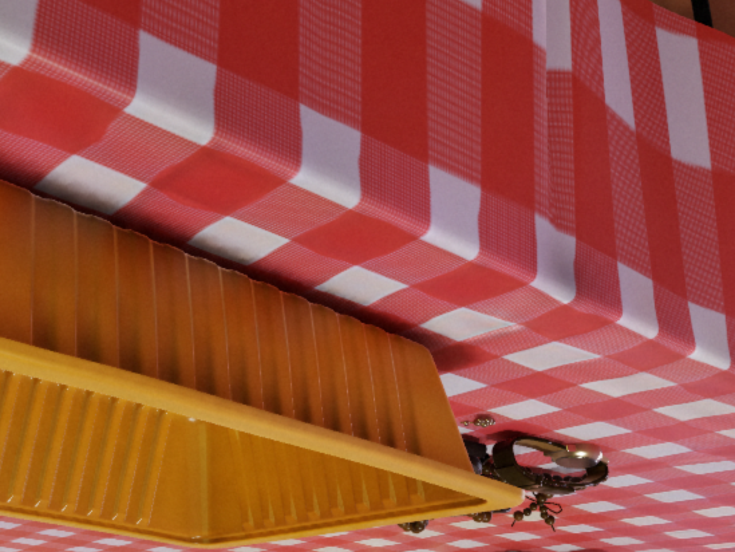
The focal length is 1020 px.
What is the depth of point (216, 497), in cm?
50.3
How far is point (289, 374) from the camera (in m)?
0.332
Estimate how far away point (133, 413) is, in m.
0.488
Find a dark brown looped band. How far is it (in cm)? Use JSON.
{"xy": [506, 458], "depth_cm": 50.7}
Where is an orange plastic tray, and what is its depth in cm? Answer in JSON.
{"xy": [248, 393], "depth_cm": 31.4}
